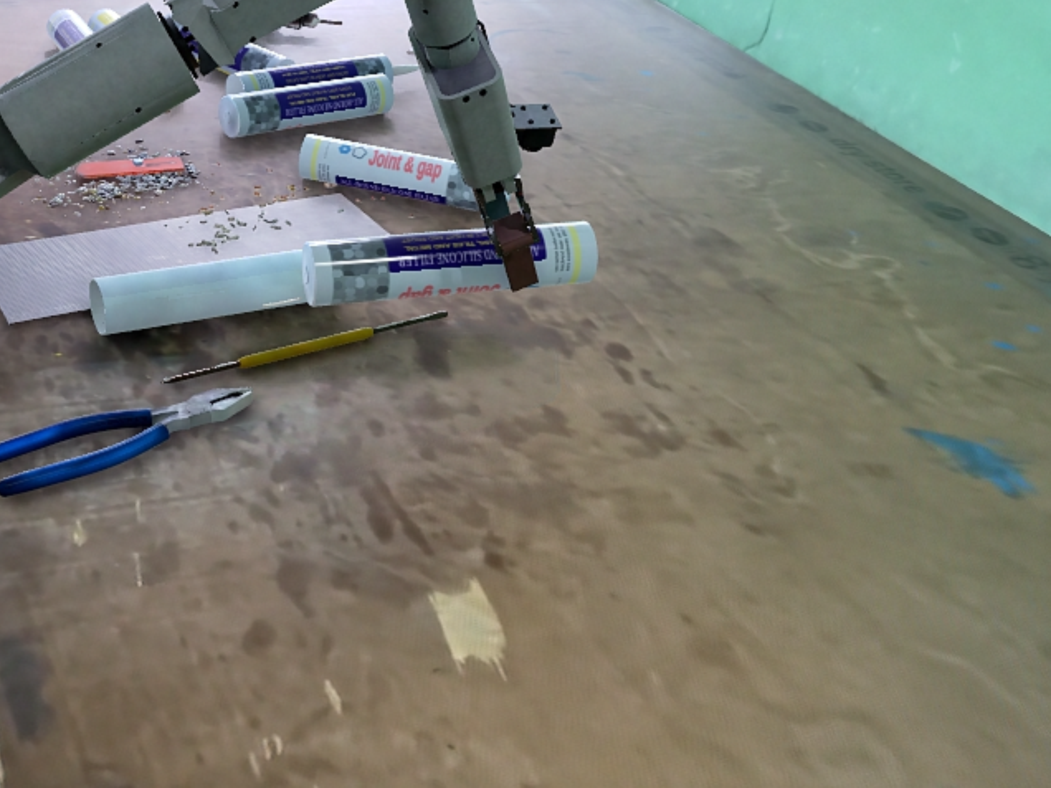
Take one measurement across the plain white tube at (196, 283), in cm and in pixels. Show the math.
Actual size ≈ 4.6 cm
Edges: (194, 264), (201, 318)
Apparent size = √((201 − 194)² + (318 − 264)²) = 54 px
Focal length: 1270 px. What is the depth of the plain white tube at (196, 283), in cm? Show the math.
Distance = focal length × actual size / apparent size = 1270 × 4.6 / 54 = 108.2 cm
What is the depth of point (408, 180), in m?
1.323
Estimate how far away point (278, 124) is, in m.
1.458
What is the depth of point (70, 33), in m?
1.571
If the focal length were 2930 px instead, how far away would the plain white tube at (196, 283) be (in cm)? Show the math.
Distance = focal length × actual size / apparent size = 2930 × 4.6 / 54 = 249.6 cm
